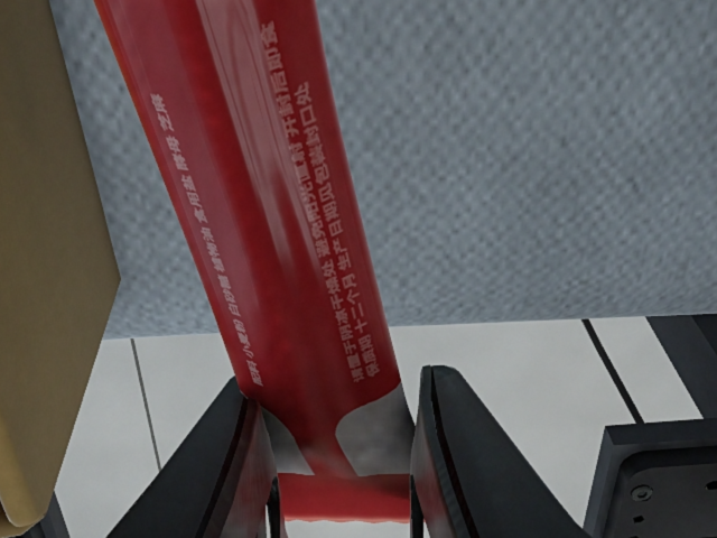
Give me the depth of pixel <413, 337>. Answer in inches. A rough figure will do. 30 inches
Please report the distance between the lens and pixel <400, 503>. Answer in inches. A rough figure will do. 4 inches
Which one is farther, camera-wise: pixel <622, 55> or pixel <379, 373>? pixel <622, 55>
How far into the scene is pixel <80, 71>, counting from the camera? Answer in inches. A rough figure will do. 10 inches
